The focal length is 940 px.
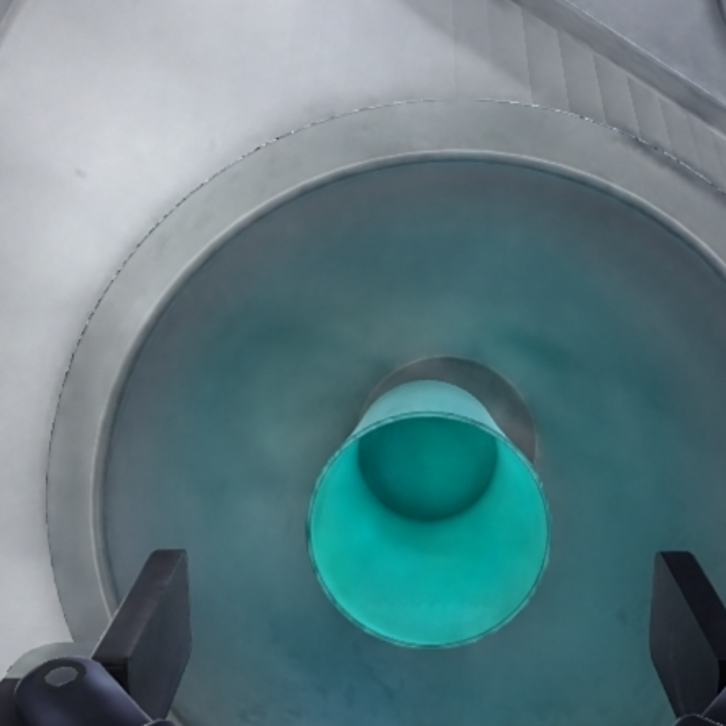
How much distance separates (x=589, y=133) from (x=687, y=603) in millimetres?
87

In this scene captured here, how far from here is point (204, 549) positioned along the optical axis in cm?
22.9

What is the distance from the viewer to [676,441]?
226 millimetres

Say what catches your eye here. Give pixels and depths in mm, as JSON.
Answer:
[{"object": "teal cup", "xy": [438, 569], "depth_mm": 222}]

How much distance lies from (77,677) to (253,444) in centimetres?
11.2

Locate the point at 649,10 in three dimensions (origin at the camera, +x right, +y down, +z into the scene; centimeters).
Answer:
(5.0, -6.1, 16.1)

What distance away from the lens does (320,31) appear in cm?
18.0

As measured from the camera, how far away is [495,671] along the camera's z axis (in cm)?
23.9

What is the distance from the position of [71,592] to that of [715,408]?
0.146 m

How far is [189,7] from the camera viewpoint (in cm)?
18.1

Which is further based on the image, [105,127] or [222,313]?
[222,313]

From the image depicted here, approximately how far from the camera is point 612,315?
8.84 inches

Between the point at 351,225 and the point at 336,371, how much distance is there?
4.8 cm

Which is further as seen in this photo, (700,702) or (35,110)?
(35,110)

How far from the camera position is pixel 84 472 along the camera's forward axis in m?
0.192

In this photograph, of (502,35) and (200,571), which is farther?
(200,571)

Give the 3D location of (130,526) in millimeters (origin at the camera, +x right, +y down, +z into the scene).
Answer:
(-50, 35, 207)

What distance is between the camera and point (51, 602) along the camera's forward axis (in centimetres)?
20.1
